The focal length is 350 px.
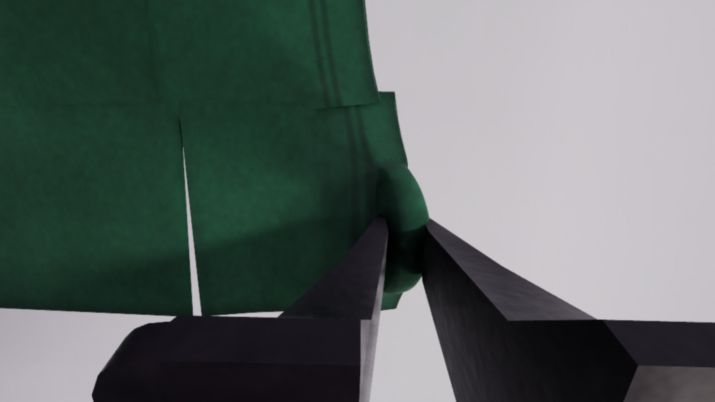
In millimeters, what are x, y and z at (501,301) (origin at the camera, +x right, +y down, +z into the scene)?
(27, 19, 66)

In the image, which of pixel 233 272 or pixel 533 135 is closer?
pixel 233 272

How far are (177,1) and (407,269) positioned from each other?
11.5cm

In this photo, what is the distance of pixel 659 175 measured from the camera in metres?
0.45

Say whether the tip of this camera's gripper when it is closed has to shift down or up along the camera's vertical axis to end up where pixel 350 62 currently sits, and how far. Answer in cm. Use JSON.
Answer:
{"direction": "up", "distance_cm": 5.8}

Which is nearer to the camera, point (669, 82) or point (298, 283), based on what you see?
point (298, 283)

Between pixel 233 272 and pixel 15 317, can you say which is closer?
pixel 233 272

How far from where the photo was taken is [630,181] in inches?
17.48

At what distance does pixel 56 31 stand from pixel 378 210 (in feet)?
0.40

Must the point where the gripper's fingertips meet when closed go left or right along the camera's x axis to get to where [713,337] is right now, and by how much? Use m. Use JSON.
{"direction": "right", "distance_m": 0.026}

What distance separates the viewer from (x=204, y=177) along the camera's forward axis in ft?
0.41

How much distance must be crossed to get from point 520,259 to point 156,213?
17.45 inches

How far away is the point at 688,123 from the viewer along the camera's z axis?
0.43 metres

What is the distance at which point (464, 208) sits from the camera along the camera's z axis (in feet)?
1.42

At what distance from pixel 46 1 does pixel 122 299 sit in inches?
4.17

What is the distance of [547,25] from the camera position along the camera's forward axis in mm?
389

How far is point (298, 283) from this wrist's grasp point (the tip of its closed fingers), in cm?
4.7

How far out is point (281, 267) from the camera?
5.30 inches

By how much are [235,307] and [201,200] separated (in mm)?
44

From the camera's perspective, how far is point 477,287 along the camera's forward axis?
71mm

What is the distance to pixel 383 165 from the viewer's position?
4.57 inches

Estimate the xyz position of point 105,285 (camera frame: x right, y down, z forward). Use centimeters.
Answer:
(-9.6, 3.2, 13.4)

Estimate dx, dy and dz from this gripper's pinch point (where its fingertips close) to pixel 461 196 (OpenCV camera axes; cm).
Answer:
(11.4, -1.5, 31.3)

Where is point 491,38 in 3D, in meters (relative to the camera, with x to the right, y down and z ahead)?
(0.149, -0.180, 0.388)

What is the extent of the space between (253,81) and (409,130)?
0.988ft
